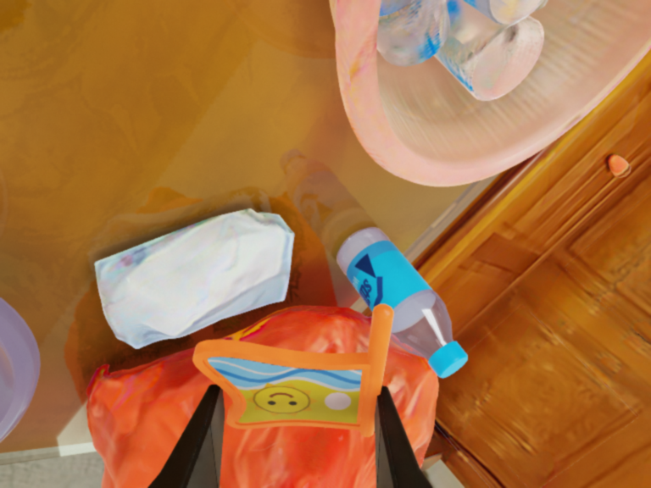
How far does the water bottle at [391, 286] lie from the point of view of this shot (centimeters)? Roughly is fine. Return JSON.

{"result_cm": 42}

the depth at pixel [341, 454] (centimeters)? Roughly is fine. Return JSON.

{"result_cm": 38}

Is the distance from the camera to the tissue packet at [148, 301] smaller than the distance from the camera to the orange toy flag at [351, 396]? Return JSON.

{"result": false}

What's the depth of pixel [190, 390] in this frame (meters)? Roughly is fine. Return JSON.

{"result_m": 0.37}

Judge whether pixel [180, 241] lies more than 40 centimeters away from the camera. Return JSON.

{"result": false}

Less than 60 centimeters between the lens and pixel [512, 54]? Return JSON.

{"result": true}

